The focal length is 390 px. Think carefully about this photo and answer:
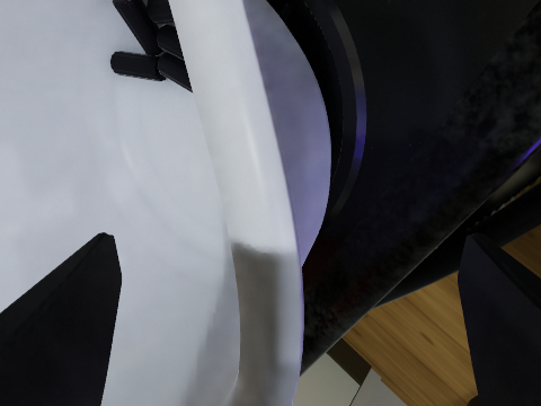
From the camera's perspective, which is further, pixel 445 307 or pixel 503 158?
pixel 445 307

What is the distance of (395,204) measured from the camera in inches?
8.70

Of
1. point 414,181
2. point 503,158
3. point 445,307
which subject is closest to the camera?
point 503,158

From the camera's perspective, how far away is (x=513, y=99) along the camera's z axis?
0.166 m

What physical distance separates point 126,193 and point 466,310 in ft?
0.917

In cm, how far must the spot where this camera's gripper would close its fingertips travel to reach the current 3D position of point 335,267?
18.7

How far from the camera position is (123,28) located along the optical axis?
26.0 centimetres

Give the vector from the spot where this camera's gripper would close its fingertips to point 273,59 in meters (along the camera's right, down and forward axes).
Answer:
(-0.003, -0.060, 0.052)

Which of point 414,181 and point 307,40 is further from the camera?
point 307,40

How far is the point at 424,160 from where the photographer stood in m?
0.204

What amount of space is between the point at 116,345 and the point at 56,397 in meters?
0.204

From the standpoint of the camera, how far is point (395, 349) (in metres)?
1.385

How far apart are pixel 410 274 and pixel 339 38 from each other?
200mm

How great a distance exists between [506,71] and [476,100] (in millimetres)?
17

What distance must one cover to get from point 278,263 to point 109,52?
0.803 feet

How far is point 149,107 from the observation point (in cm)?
28.8

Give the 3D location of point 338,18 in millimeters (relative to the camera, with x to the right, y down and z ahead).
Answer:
(36, -96, 204)

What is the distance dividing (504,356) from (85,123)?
299 millimetres

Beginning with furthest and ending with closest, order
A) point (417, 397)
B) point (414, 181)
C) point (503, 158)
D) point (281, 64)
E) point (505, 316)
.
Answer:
point (417, 397)
point (414, 181)
point (503, 158)
point (281, 64)
point (505, 316)

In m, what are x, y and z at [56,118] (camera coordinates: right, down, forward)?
(-0.149, -0.059, 0.279)

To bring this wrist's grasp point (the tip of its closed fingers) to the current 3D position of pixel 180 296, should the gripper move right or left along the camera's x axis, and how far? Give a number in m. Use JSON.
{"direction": "left", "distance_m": 0.066}

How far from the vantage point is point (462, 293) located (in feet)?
0.263

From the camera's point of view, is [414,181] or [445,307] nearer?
[414,181]

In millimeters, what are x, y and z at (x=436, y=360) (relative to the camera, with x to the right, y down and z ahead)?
(560, 528, 1303)

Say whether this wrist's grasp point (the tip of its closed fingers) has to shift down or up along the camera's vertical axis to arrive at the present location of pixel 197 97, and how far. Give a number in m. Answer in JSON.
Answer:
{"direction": "up", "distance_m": 0.034}

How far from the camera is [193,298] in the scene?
26.9 cm

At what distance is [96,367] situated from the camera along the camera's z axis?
73 mm
